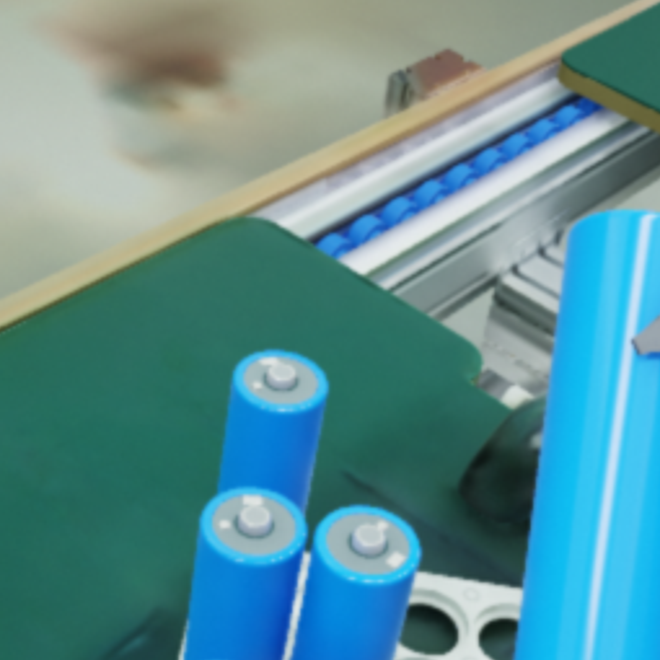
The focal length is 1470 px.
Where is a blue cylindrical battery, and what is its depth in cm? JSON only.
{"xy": [298, 386], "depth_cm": 60.9}
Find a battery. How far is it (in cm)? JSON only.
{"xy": [236, 583], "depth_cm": 53.5}
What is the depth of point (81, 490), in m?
0.752
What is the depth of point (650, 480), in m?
0.376
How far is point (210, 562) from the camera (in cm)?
53.7
